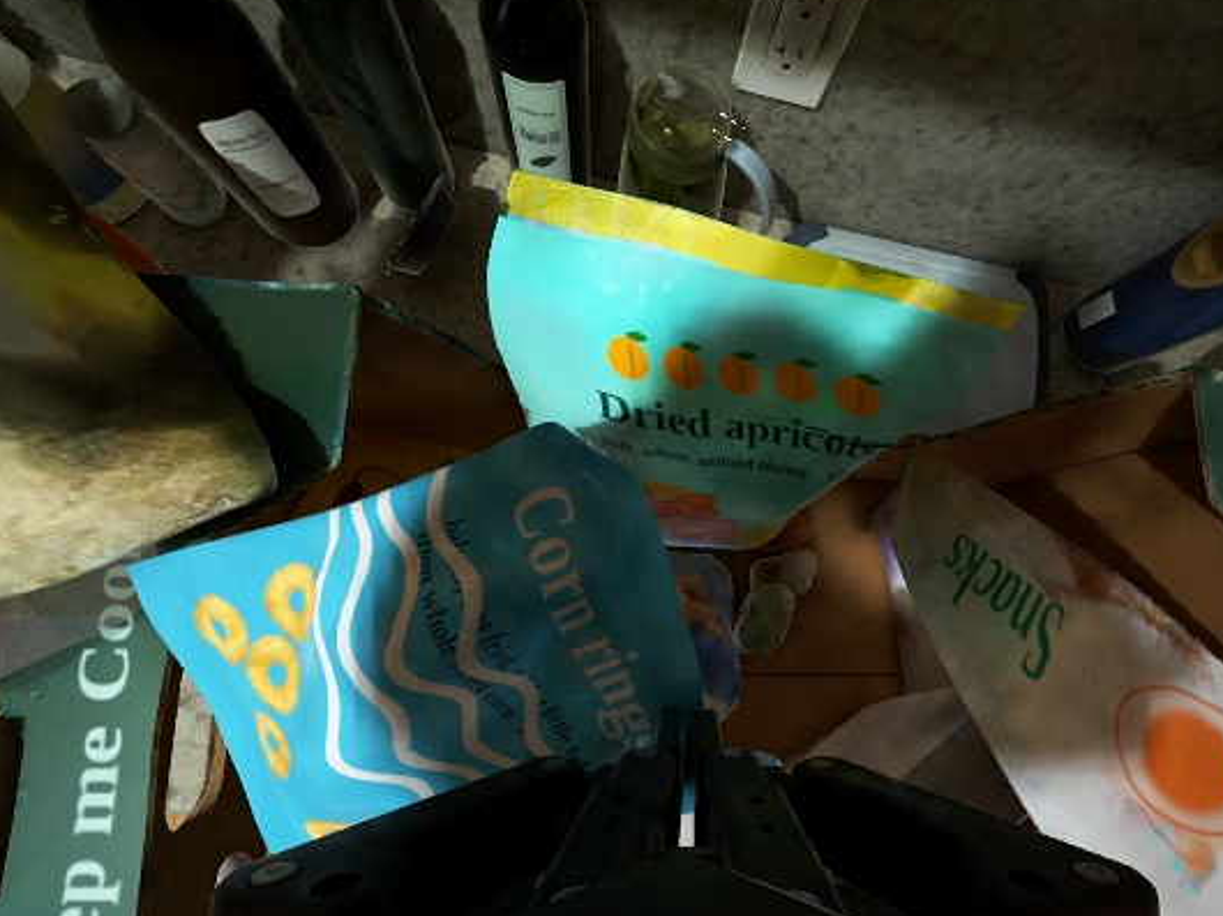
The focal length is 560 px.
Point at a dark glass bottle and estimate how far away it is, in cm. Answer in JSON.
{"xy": [241, 95], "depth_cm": 36.0}
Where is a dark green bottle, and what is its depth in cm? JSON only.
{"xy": [386, 123], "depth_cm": 42.3}
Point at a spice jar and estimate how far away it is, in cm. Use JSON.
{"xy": [81, 102], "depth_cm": 39.5}
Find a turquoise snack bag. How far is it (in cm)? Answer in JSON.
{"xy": [718, 347], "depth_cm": 27.6}
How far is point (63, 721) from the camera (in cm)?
19.2
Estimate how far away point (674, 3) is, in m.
0.38
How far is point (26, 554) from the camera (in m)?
0.15
